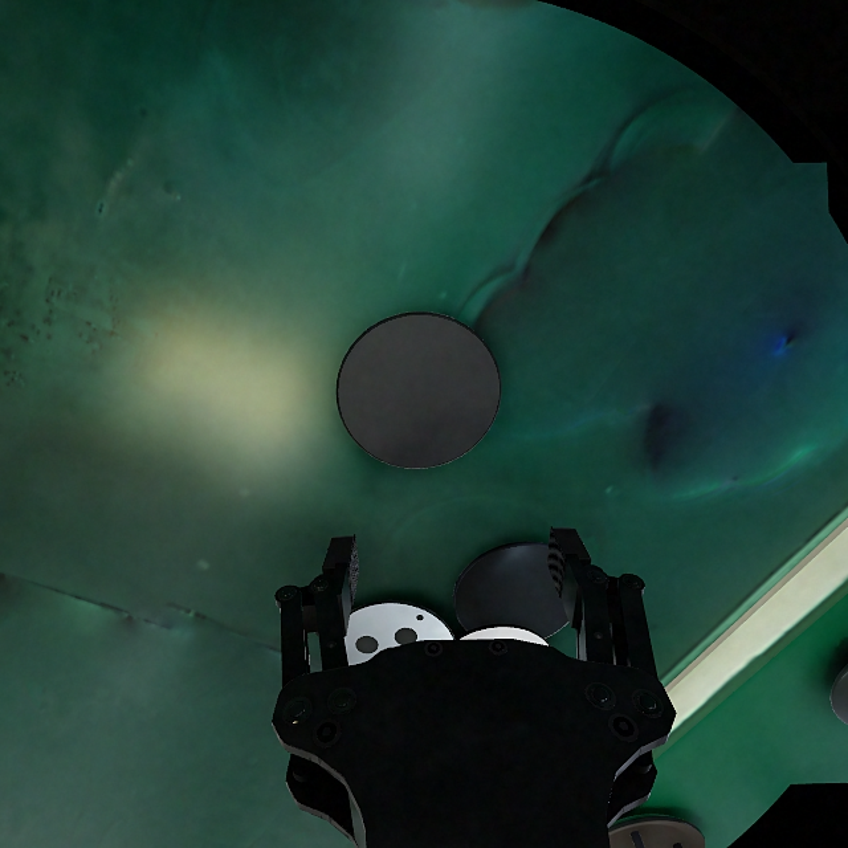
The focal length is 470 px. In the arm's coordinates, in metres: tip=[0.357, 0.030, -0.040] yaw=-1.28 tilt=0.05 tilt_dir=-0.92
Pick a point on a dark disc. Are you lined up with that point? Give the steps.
Dark disc: pixel (429, 366)
Where the gripper would land: (444, 500)
Error right in the image ≈ -0.004 m
Error up in the image ≈ 0.061 m
Image right, in the arm's axes = (cos(yaw), sin(yaw)) = (cos(-1.28), sin(-1.28)) = (0.287, -0.958)
Image up, in the arm's axes = (-sin(yaw), cos(yaw)) = (0.958, 0.287)
Move = error right × image right + error up × image up = -0.004 × (0.287, -0.958) + 0.061 × (0.958, 0.287) = (0.057, 0.021) m
Goal = tip + move = (0.357, 0.030) + (0.057, 0.021) = (0.414, 0.051) m
Length of the move = √(0.057² + 0.021²) = 0.061 m
Lined up (within 0.02 m)? 0.061 ≥ 0.02, so no
